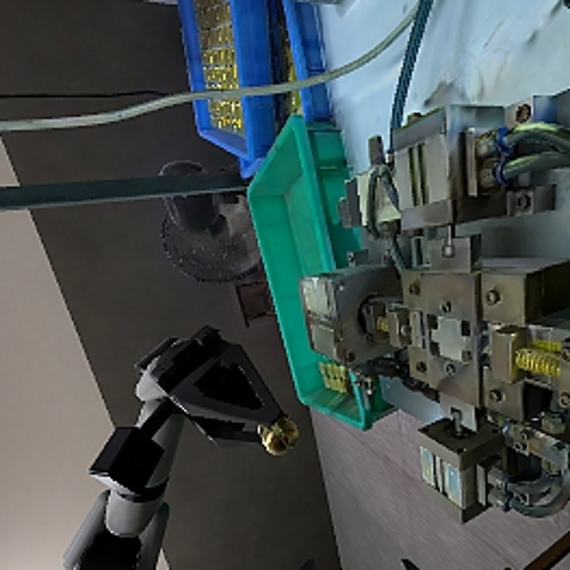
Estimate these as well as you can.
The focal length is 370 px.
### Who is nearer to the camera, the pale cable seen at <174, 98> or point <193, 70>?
the pale cable seen at <174, 98>

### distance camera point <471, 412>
approximately 246 mm

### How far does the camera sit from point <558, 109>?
approximately 223 mm

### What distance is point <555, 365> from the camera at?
approximately 169 mm

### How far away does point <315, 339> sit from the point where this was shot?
approximately 430 mm

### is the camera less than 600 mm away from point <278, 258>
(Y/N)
N

